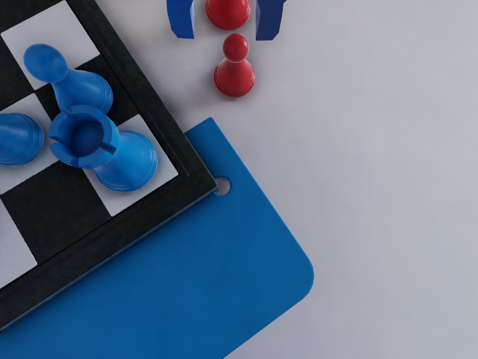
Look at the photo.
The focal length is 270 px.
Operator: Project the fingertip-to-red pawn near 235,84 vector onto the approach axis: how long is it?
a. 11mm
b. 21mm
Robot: b
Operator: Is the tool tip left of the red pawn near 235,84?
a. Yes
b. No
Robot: a
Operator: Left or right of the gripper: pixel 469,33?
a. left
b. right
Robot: b
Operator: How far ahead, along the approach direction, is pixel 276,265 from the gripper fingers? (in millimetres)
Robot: 17mm
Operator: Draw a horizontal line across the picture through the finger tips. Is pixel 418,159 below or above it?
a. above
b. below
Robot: b
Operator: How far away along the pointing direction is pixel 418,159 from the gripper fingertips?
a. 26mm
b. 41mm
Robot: a
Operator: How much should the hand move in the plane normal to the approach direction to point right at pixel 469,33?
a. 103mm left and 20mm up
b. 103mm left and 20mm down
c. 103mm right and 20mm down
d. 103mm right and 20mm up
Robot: d
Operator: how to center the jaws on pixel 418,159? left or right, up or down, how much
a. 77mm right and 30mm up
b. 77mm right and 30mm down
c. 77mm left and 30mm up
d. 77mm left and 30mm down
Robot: b
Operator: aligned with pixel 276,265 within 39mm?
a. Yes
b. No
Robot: b
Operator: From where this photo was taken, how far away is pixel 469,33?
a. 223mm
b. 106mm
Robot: b
